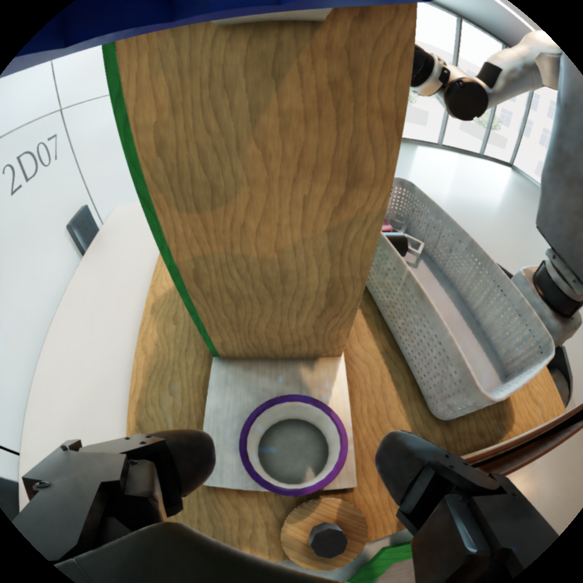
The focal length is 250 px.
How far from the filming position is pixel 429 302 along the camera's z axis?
0.445 feet

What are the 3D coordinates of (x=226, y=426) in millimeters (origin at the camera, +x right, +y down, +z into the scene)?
(-40, 84, 137)

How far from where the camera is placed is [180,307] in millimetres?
208

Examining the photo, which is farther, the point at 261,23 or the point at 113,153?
the point at 113,153

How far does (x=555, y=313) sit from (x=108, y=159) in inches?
30.65

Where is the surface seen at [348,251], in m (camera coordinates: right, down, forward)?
(0.023, -0.016, 0.099)

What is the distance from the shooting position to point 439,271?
23.4 centimetres

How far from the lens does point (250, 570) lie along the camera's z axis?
0.45 inches

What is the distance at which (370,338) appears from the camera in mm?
188

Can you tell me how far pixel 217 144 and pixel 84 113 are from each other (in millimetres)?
448

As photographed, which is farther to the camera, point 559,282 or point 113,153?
point 113,153

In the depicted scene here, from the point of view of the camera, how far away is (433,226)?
232 mm

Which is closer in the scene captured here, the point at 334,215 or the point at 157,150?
the point at 157,150

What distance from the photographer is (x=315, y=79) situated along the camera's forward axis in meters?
0.051

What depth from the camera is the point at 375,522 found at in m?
0.098

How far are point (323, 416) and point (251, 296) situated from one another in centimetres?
6.8

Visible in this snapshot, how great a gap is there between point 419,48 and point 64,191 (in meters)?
0.499
